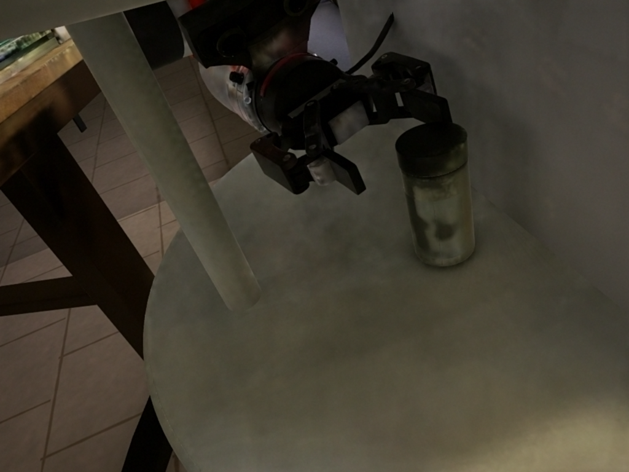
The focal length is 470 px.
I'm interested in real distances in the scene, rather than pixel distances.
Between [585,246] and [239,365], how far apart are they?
23.2cm

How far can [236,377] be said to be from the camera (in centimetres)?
31.6

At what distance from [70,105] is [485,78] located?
0.677m

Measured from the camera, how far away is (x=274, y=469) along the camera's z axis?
260 millimetres

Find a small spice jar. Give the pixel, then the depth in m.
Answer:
(440,219), 0.310 m

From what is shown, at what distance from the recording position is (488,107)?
326 millimetres

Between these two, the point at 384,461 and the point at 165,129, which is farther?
the point at 165,129

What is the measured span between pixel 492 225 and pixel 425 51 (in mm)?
149

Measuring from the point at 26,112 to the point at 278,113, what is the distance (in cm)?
48.0

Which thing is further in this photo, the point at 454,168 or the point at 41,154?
the point at 41,154

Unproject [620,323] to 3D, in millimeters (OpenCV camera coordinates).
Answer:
(173, 50, 269)

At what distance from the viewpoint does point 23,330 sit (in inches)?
57.09

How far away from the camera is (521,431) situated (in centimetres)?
24.0

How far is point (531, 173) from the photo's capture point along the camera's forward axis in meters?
0.309

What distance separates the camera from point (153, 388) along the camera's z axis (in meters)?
0.330

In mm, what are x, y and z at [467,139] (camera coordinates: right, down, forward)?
(92, -59, 287)

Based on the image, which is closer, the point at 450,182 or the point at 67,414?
the point at 450,182

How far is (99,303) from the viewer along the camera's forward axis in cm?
82.9
